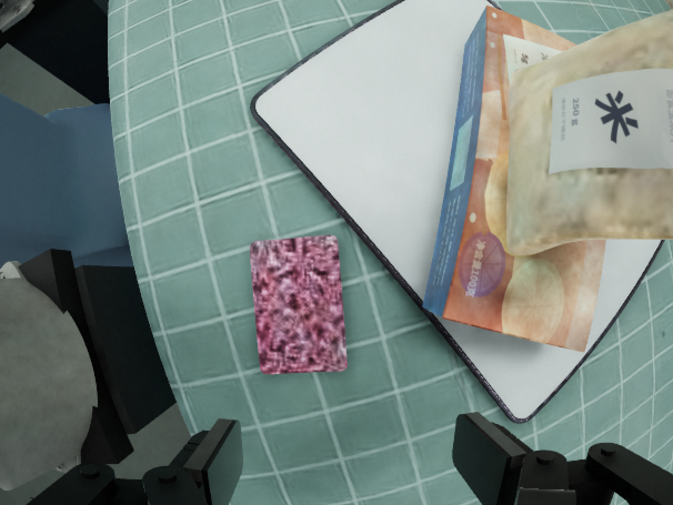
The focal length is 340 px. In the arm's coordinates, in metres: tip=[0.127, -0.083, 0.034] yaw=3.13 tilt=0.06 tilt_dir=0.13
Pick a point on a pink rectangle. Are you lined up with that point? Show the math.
Pink rectangle: pixel (303, 329)
Spot straight below the gripper: (346, 366)
Offset right in the image ≈ -0.026 m
Offset up in the image ≈ 0.026 m
Image right, in the arm's axes = (cos(yaw), sin(yaw)) = (cos(3.13), sin(3.13)) = (-1.000, 0.012)
Image up, in the arm's axes = (-sin(yaw), cos(yaw)) = (-0.012, -1.000)
Move = offset right × image right + offset up × image up = -0.026 × (-1.000, 0.012) + 0.026 × (-0.012, -1.000) = (0.026, -0.026) m
Target = tip + move = (0.127, -0.083) + (0.026, -0.026) = (0.153, -0.109) m
Length of the move = √(0.026² + (-0.026)²) = 0.037 m
Lined up (within 0.02 m)? 0.037 ≥ 0.02, so no
